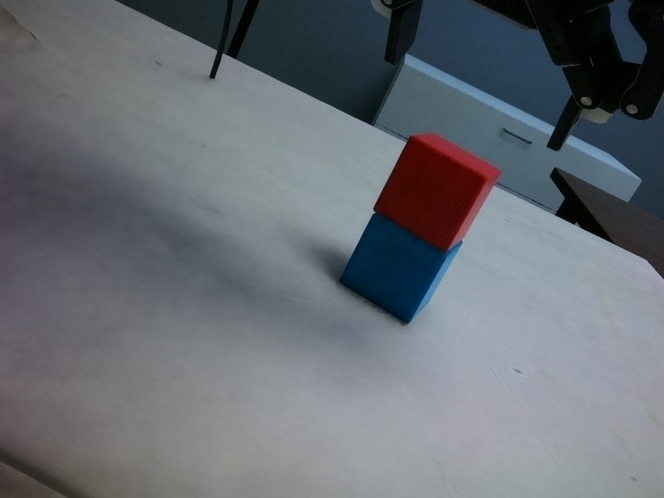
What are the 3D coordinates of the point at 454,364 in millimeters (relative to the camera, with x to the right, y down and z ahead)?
(69, 65, 412)

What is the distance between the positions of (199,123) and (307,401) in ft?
1.186

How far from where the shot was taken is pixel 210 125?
24.49 inches

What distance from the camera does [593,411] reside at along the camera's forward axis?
442 mm

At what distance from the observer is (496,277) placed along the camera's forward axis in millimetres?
598

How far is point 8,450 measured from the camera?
8.32 inches

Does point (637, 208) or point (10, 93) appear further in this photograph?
point (637, 208)

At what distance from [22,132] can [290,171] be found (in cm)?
23.0

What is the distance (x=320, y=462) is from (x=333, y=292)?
6.20 inches

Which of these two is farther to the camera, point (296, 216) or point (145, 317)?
point (296, 216)

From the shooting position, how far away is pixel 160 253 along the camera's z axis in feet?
1.221

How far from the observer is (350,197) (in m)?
0.617

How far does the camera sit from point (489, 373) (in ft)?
1.386

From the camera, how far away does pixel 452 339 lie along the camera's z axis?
44.3cm

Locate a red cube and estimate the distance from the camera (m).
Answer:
[457, 185], 0.402 m

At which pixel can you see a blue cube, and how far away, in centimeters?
(393, 265), 42.5 centimeters

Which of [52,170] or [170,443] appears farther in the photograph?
[52,170]

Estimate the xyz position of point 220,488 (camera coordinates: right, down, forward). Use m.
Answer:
(-0.037, 0.080, 0.242)

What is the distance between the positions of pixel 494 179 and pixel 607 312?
290 millimetres
